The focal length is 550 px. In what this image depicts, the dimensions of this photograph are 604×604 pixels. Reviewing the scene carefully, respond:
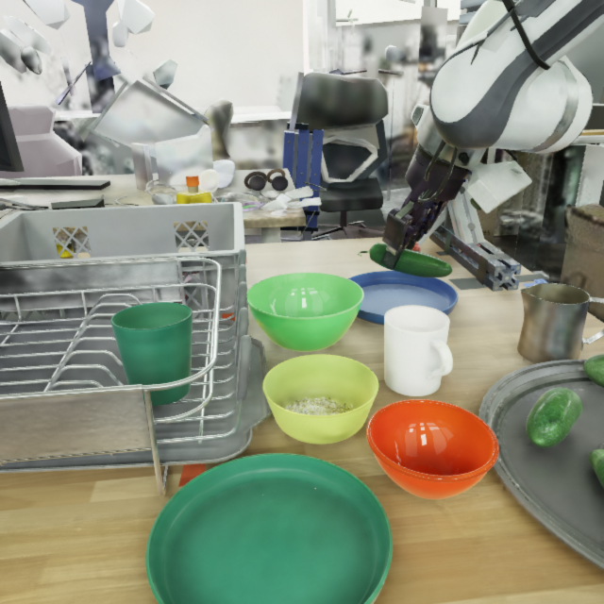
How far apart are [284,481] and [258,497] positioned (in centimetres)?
3.0

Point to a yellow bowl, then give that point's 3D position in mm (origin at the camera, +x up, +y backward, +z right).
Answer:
[309,381], at (-90, -626, 8)

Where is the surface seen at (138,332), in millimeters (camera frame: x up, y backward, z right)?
(-27, -490, -145)

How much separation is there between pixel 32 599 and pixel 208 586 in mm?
126

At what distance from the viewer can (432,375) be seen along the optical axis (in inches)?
23.77

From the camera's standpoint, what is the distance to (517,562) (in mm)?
420

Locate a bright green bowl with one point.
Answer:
(309, 324)

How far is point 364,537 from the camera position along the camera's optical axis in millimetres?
441

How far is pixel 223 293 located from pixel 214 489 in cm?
33.5

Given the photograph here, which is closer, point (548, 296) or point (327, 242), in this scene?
point (548, 296)

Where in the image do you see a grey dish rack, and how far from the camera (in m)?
(63, 432), 0.447 m

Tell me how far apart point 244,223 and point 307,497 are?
0.96m

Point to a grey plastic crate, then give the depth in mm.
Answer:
(157,238), 1003 mm

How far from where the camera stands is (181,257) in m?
0.73

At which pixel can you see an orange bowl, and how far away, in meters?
(438, 467), 0.515 meters

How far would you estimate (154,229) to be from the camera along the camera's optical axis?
3.268 ft

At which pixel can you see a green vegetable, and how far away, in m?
[405,263], 0.790 m

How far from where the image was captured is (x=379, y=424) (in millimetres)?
513

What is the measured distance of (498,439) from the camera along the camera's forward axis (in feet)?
1.81

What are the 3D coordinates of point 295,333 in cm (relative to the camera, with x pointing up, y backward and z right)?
(-3.9, -68.5, -0.8)

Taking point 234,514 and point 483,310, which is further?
point 483,310

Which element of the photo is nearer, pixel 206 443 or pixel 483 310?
pixel 206 443

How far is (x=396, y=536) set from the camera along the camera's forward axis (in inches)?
17.53
